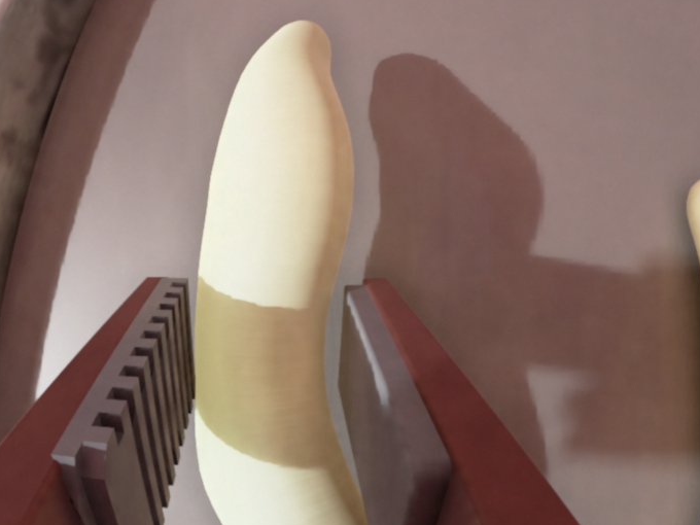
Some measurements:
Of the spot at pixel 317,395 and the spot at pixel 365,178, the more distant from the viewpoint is the spot at pixel 365,178.
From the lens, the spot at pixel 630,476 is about 0.097 m away.
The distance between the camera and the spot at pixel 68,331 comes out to 0.101 m.
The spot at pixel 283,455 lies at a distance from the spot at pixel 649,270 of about 0.101 m.
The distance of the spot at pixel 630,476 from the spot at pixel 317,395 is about 0.090 m.
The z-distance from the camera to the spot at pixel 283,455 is 0.060 m.
